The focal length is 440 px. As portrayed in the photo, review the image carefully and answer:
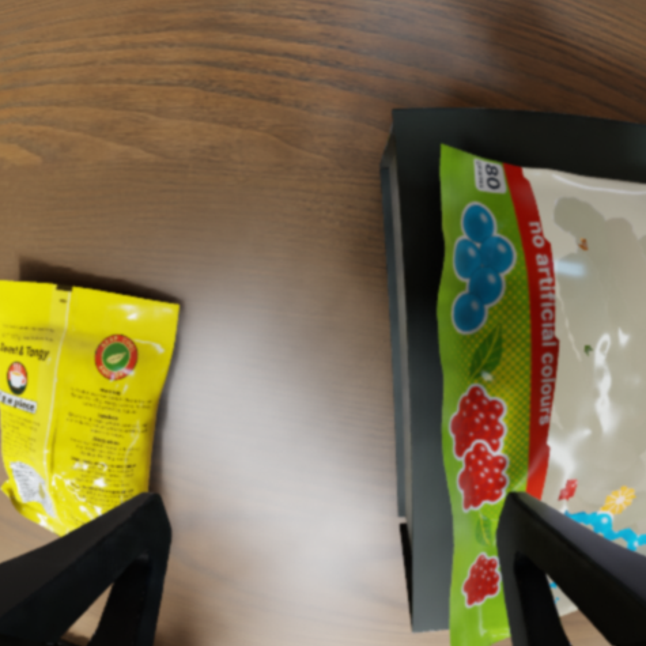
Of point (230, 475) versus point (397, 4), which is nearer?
point (397, 4)

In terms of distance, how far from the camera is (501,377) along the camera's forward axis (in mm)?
97

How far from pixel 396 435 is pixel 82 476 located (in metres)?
0.160

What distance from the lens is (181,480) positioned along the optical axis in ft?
0.750

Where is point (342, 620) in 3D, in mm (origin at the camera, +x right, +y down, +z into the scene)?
(10, 194, 242)

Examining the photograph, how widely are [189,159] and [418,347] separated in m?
0.145

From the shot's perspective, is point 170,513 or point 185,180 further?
point 170,513

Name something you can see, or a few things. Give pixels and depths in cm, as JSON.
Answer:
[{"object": "yellow snack bag", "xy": [98, 382], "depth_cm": 19.4}]

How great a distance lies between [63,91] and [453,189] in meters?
0.222

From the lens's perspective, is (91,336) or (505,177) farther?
(91,336)

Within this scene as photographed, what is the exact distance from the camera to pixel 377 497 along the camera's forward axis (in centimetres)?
22.0

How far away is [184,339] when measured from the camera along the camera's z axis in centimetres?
21.2

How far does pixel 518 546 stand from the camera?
76mm

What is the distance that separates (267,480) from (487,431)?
154 mm

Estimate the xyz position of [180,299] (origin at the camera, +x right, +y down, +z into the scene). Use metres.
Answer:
(-0.070, -0.012, 0.208)

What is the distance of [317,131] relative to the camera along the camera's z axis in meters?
0.188

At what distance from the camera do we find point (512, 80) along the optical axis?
0.571 ft

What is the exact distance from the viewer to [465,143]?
106 mm
